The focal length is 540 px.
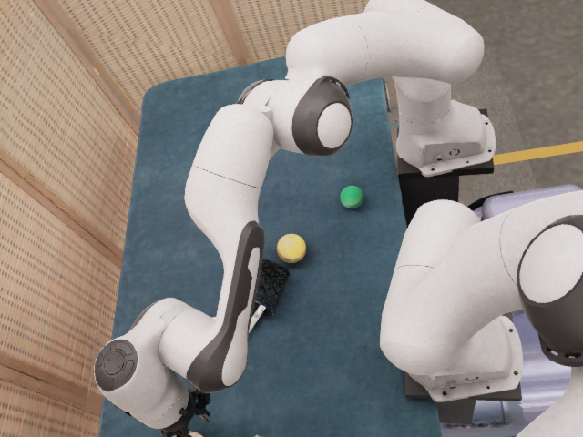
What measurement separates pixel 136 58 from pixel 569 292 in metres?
1.76

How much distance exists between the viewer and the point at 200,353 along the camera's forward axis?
769 millimetres

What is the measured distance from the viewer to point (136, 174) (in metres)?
1.49

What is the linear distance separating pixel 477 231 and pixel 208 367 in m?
0.41

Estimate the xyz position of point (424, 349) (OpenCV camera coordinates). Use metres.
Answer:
(0.166, 0.164, 0.681)

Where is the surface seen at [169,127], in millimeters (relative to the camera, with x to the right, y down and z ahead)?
(-348, -262, 1553)

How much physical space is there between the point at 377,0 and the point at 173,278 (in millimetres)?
759

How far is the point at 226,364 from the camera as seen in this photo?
77.2 cm

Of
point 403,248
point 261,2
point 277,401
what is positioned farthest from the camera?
point 261,2

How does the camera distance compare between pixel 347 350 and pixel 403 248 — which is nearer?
pixel 403 248

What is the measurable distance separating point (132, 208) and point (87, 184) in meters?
0.43

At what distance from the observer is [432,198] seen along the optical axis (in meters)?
1.37

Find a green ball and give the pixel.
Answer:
(348, 197)

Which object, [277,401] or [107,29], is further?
[107,29]

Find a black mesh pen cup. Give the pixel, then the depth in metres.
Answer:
(281,270), 1.161 metres

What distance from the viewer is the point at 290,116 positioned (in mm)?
804

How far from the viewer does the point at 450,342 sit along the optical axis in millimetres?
680

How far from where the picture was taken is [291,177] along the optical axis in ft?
4.46

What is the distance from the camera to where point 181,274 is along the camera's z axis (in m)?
1.29
